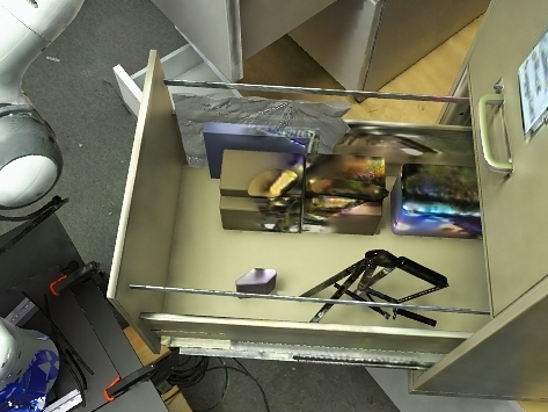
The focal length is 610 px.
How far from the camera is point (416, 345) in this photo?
863 mm

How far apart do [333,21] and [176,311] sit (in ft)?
2.021

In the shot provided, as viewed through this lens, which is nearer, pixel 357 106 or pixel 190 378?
pixel 357 106

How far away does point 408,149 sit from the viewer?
38.79 inches

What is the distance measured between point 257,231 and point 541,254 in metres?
0.543

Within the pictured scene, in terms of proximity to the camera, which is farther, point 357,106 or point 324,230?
point 357,106

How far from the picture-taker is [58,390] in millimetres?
1149

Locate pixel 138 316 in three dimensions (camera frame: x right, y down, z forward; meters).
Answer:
(-0.176, 0.143, 0.791)

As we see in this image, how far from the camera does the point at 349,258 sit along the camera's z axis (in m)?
1.003

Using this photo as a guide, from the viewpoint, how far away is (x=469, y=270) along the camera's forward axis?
0.996 metres

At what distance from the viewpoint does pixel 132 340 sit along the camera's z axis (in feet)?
6.136

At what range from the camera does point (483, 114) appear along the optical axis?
2.161ft

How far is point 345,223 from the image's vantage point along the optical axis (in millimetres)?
979

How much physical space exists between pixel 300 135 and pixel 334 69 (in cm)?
39.0

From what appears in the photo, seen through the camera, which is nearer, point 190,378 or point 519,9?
point 519,9

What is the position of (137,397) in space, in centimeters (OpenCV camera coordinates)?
(-26.1, 36.5, 115.9)

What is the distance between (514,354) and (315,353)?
283 mm
